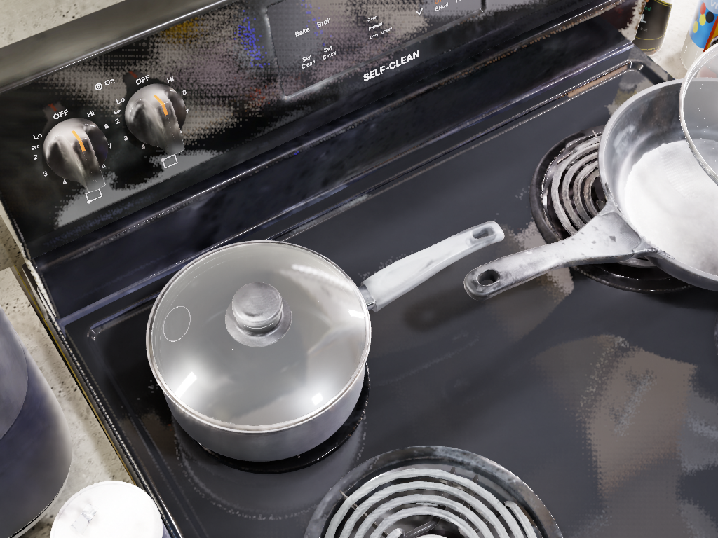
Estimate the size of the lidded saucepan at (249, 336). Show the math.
Real size ≈ 19.0 cm
Edge pixels: (148, 336), (369, 336)
Apparent size = 369 − 148 = 221 px
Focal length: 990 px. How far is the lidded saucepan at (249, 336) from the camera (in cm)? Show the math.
Distance from the camera = focal length × real size ÷ apparent size = 990 × 19.0 ÷ 221 = 85.1 cm
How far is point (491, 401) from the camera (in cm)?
93.2
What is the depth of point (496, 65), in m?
1.073
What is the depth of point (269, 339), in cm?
82.7
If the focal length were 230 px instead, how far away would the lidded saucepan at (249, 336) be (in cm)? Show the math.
Distance from the camera = focal length × real size ÷ apparent size = 230 × 19.0 ÷ 221 = 19.8 cm
